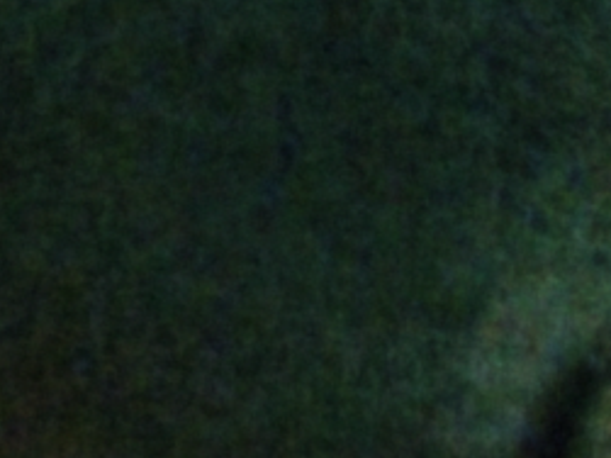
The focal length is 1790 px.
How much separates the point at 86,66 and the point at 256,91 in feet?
0.035

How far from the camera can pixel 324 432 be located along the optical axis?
104 millimetres

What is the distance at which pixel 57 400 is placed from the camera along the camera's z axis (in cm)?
10.4

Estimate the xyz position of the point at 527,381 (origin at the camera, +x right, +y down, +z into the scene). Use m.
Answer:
(0.013, 0.009, 0.108)

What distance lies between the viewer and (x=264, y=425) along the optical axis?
0.103 m

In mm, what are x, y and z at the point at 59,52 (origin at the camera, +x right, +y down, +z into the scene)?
(-15, -11, 113)

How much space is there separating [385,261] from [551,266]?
0.011 metres

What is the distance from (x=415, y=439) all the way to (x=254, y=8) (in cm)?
3.0

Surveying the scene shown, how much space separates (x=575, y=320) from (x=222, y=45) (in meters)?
0.028

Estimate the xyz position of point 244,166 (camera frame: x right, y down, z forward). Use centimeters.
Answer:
(-0.4, -0.4, 11.1)

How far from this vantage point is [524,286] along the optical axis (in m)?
0.112

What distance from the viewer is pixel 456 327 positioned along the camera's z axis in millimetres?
109

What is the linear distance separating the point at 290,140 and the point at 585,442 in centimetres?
2.6

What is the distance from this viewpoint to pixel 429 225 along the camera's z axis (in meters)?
0.112

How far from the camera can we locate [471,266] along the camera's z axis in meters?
0.111

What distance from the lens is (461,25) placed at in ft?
0.388

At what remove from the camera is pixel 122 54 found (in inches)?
4.45
